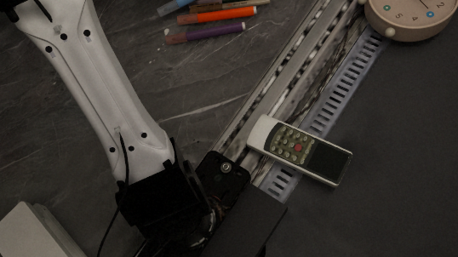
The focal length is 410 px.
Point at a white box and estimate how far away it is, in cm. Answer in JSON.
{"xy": [32, 239], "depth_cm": 54.8}
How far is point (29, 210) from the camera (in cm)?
56.5
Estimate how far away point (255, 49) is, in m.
0.650
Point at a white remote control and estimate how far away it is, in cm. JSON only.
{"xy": [306, 155], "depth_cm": 54.7}
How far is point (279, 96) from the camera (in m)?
0.611
